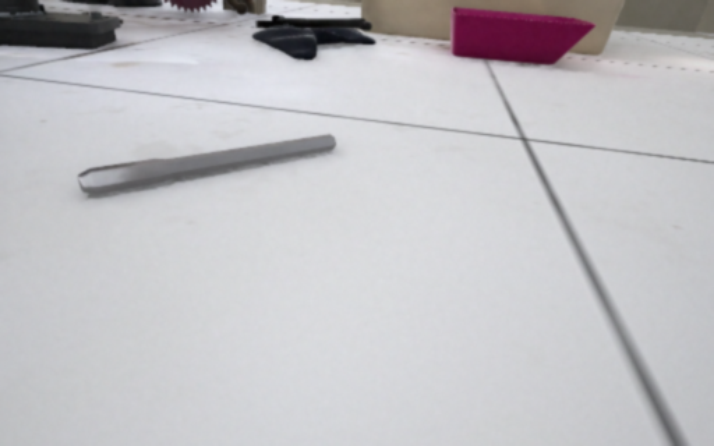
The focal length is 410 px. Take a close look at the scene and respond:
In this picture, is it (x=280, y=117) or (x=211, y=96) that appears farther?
(x=211, y=96)

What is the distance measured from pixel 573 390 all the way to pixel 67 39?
517 millimetres

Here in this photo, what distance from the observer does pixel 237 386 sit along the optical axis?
0.097 meters

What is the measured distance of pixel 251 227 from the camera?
157mm

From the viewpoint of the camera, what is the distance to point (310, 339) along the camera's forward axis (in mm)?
111

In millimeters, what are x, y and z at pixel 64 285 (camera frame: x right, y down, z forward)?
(-88, 19, 123)

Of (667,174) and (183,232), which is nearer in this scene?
(183,232)

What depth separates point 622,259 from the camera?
6.09 inches

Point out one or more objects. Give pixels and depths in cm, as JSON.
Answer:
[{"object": "pink plastic basket", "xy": [520, 27], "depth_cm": 49.1}, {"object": "dark rag", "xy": [286, 35], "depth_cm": 50.4}]

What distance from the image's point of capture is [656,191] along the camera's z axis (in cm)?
21.1

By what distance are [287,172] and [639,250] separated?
6.10 inches

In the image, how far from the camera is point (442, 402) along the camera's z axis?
0.320 feet

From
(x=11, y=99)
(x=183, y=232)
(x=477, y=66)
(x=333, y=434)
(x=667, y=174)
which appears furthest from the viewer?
(x=477, y=66)

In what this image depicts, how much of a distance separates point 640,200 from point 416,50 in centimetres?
42.6

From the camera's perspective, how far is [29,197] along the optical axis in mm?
165

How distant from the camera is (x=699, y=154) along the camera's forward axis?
0.267 metres

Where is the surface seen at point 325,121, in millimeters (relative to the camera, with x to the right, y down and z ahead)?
(-21, -67, 271)

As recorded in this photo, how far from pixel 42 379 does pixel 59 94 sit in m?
0.264
